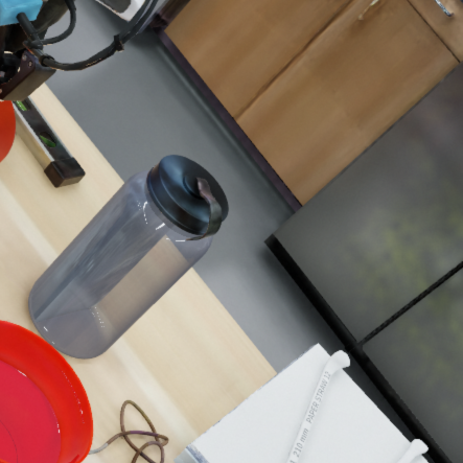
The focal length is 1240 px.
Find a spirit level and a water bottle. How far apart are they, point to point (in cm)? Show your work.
Spirit level: at (28, 129), depth: about 127.4 cm
Water bottle: at (142, 241), depth: about 102.5 cm
Gap across the image: about 16.7 cm
Depth gap = 127.4 - 102.5 = 24.9 cm
Distance = sqrt(gap across the image^2 + depth gap^2) = sqrt(16.7^2 + 24.9^2) = 30.0 cm
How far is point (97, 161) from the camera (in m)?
1.342
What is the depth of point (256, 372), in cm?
128.0
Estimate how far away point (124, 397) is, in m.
1.137
